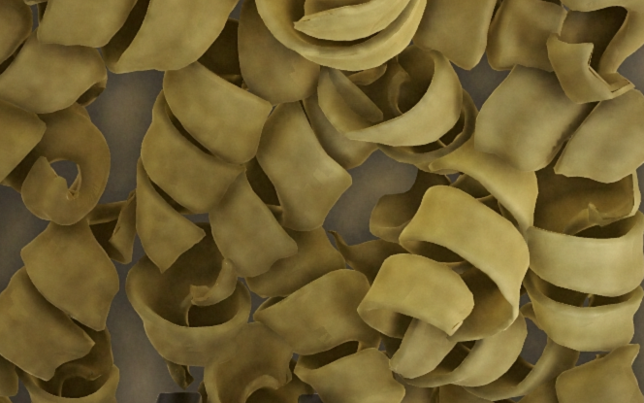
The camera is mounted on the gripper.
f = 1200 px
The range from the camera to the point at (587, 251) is 17.2 cm.
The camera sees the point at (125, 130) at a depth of 18.9 cm.
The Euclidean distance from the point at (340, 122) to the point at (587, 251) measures 4.0 cm.
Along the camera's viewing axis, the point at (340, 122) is 17.1 cm out.
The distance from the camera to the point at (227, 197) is 18.3 cm.
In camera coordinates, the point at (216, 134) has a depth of 17.2 cm.
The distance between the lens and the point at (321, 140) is 18.0 cm.
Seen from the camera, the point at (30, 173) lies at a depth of 17.2 cm.
